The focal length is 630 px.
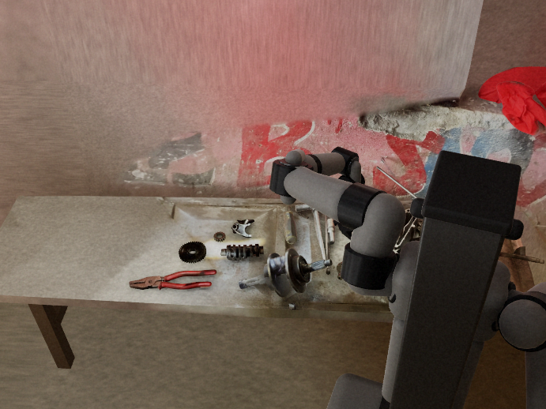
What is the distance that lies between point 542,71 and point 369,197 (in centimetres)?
107.7

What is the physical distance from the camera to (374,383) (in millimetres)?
1778

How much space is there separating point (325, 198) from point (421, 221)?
59.1cm

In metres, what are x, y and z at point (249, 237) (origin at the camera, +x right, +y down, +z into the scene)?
(-0.066, 0.091, 1.754)

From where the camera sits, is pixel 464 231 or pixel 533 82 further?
pixel 533 82

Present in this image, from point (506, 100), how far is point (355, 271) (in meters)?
0.92

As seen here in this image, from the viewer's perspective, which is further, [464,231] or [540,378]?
[540,378]

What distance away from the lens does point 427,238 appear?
0.84 meters

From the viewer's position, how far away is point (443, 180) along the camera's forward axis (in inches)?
32.90

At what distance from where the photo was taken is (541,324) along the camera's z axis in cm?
102.8

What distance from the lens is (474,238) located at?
31.79 inches

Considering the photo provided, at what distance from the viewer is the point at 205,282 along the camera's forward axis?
1652mm

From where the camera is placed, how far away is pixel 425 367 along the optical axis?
1024 millimetres

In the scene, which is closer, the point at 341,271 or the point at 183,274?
the point at 341,271

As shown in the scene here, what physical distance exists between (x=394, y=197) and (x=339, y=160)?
40.2cm

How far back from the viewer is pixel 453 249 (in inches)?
32.84

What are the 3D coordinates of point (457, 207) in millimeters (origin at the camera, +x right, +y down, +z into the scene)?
(233, 3, 797)
